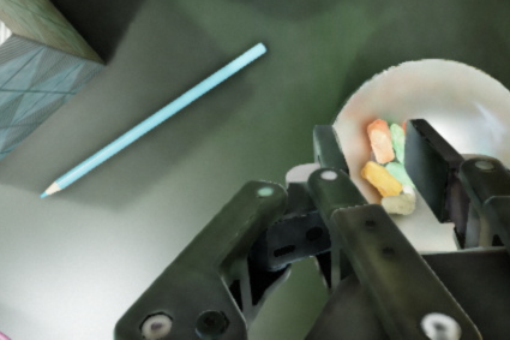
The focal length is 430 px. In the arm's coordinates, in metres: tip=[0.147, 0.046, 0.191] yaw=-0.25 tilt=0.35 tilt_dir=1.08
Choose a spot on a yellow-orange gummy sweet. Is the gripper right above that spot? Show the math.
Yellow-orange gummy sweet: pixel (388, 180)
Going straight down, the gripper lands at: (308, 127)
Offset right in the picture ≈ 0.049 m
Offset up in the picture ≈ -0.038 m
Picture right, in the arm's axes = (cos(yaw), sin(yaw)) = (cos(-0.25), sin(-0.25)) = (0.969, -0.247)
Picture up, in the arm's axes = (-sin(yaw), cos(yaw)) = (0.247, 0.969)
Move = offset right × picture right + offset up × picture up = 0.049 × (0.969, -0.247) + (-0.038) × (0.247, 0.969) = (0.038, -0.049) m
Goal = tip + move = (0.147, 0.046) + (0.038, -0.049) = (0.185, -0.003) m
Length of the move = √(0.038² + (-0.049)²) = 0.062 m
Lined up (within 0.02 m)? 0.062 ≥ 0.02, so no
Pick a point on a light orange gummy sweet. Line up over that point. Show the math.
Light orange gummy sweet: pixel (385, 150)
Going straight down, the gripper lands at: (308, 127)
Offset right in the picture ≈ 0.049 m
Offset up in the picture ≈ -0.018 m
Picture right, in the arm's axes = (cos(yaw), sin(yaw)) = (cos(-0.25), sin(-0.25)) = (0.969, -0.247)
Picture up, in the arm's axes = (-sin(yaw), cos(yaw)) = (0.247, 0.969)
Move = offset right × picture right + offset up × picture up = 0.049 × (0.969, -0.247) + (-0.018) × (0.247, 0.969) = (0.043, -0.030) m
Goal = tip + move = (0.147, 0.046) + (0.043, -0.030) = (0.190, 0.016) m
Length of the move = √(0.043² + (-0.030)²) = 0.052 m
Already lined up (within 0.02 m)? 0.052 ≥ 0.02, so no
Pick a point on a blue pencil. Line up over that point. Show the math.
Blue pencil: pixel (123, 142)
Going straight down, the gripper lands at: (308, 127)
Offset right in the picture ≈ -0.122 m
Offset up in the picture ≈ -0.001 m
Picture right, in the arm's axes = (cos(yaw), sin(yaw)) = (cos(-0.25), sin(-0.25)) = (0.969, -0.247)
Picture up, in the arm's axes = (-sin(yaw), cos(yaw)) = (0.247, 0.969)
Move = offset right × picture right + offset up × picture up = -0.122 × (0.969, -0.247) + (-0.001) × (0.247, 0.969) = (-0.118, 0.029) m
Goal = tip + move = (0.147, 0.046) + (-0.118, 0.029) = (0.029, 0.075) m
Length of the move = √((-0.118)² + 0.029²) = 0.122 m
Already lined up (within 0.02 m)? 0.122 ≥ 0.02, so no
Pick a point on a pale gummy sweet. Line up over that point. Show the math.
Pale gummy sweet: pixel (393, 202)
Going straight down, the gripper lands at: (308, 127)
Offset right in the picture ≈ 0.049 m
Offset up in the picture ≈ -0.051 m
Picture right, in the arm's axes = (cos(yaw), sin(yaw)) = (cos(-0.25), sin(-0.25)) = (0.969, -0.247)
Picture up, in the arm's axes = (-sin(yaw), cos(yaw)) = (0.247, 0.969)
Move = offset right × picture right + offset up × picture up = 0.049 × (0.969, -0.247) + (-0.051) × (0.247, 0.969) = (0.035, -0.062) m
Goal = tip + move = (0.147, 0.046) + (0.035, -0.062) = (0.182, -0.016) m
Length of the move = √(0.035² + (-0.062)²) = 0.071 m
Already lined up (within 0.02 m)? 0.071 ≥ 0.02, so no
